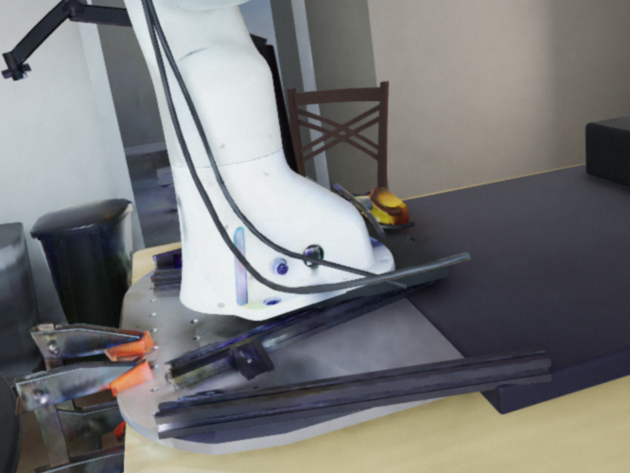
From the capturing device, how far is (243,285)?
62.5 centimetres

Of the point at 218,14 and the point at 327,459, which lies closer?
the point at 327,459

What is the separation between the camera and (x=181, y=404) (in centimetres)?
51.7

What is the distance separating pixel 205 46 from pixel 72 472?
0.391 m

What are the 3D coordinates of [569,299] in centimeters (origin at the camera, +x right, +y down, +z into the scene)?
(24.4, 6.0, 61.5)

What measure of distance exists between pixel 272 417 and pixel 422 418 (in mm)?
117

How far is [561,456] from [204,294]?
351 millimetres

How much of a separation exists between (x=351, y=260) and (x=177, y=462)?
0.822 ft

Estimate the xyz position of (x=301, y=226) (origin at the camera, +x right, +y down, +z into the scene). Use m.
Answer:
(-0.013, -0.010, 0.637)

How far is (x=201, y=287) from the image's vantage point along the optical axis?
2.130 ft

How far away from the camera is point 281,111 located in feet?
3.250

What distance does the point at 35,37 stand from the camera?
0.976 m

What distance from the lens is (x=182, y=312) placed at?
728 mm

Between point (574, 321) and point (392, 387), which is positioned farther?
point (574, 321)

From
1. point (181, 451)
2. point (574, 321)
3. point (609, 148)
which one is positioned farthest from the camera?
point (609, 148)

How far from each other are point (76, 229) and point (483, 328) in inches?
84.51

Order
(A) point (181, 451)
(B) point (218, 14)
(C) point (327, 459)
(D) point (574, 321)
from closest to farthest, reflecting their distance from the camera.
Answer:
(C) point (327, 459), (A) point (181, 451), (D) point (574, 321), (B) point (218, 14)

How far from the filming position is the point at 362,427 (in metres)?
0.523

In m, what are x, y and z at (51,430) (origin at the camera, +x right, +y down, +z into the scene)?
(-0.219, 0.162, 0.583)

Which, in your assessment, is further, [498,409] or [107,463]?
[107,463]

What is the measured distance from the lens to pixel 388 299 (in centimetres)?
66.9

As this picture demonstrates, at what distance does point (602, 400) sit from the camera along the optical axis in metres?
0.505

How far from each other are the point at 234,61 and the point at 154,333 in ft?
0.936
